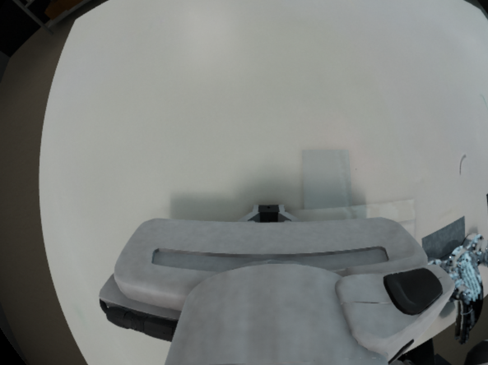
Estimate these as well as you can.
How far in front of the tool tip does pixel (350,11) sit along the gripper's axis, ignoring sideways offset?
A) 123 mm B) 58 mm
A
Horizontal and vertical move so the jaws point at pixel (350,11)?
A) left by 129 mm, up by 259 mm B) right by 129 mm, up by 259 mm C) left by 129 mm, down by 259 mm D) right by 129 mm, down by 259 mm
B
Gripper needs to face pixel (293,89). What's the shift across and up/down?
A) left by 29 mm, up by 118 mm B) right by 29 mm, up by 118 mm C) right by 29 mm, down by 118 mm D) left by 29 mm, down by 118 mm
B
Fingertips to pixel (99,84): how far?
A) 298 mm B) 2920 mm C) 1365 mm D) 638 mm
A
